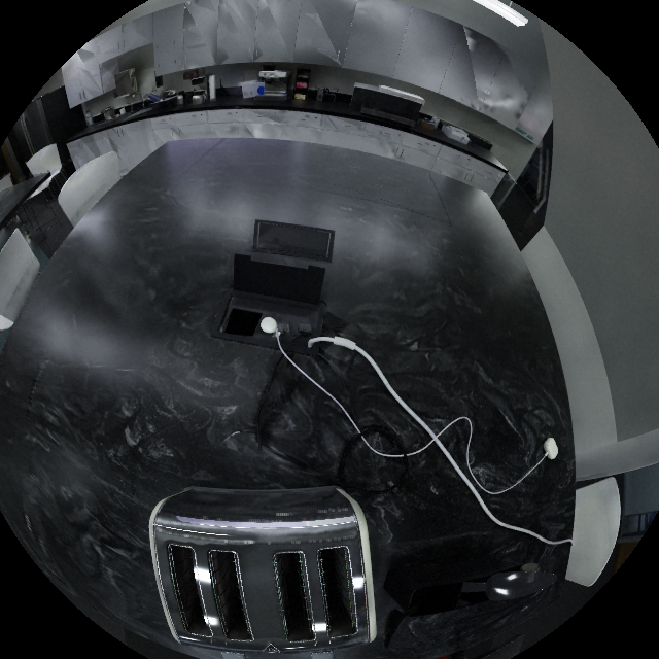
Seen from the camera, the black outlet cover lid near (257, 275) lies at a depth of 530 mm.
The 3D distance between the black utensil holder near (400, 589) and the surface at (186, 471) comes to 414 mm.
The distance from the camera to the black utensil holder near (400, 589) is 252 mm.
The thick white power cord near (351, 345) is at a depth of 490 mm.
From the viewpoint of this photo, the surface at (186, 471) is 361 mm away.
